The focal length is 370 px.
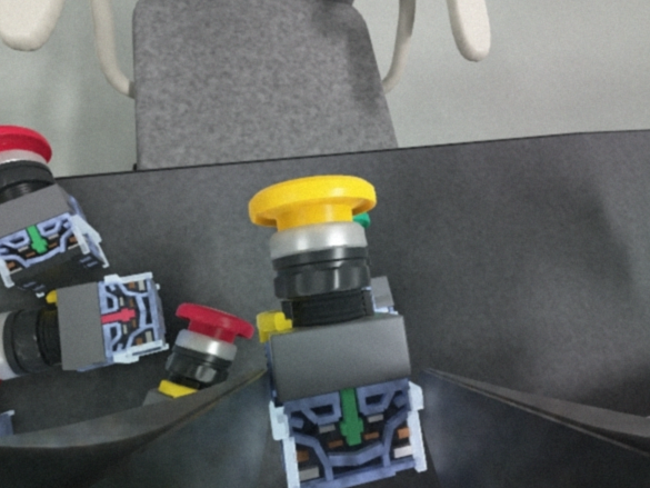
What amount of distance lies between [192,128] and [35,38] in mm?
217

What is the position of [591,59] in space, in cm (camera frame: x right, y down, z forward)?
(111.6, -77.2, 153.5)

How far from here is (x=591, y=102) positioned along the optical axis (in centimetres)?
145.3

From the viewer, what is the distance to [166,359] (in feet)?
0.634

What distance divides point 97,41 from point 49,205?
1.491ft

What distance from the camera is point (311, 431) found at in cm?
9.3

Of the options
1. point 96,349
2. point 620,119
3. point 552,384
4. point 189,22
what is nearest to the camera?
point 96,349

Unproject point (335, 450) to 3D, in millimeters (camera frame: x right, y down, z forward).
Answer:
(3, 53, 93)

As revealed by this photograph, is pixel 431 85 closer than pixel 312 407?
No

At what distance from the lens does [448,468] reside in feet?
0.262

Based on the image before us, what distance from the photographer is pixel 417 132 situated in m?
1.221

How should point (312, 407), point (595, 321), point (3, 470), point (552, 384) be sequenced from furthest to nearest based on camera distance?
point (595, 321)
point (552, 384)
point (312, 407)
point (3, 470)

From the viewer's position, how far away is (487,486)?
0.063 m

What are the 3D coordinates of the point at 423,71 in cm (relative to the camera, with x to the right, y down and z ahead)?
(35.5, -61.8, 131.1)

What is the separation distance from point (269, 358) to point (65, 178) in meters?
0.187

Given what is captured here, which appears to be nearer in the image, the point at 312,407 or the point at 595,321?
the point at 312,407

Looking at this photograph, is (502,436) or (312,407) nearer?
(502,436)

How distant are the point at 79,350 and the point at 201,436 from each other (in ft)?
0.470

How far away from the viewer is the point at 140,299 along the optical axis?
0.563 feet

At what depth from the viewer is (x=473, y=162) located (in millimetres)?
277

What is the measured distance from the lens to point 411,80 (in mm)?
1285

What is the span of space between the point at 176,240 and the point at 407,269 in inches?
5.67

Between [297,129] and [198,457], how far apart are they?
1.860 ft
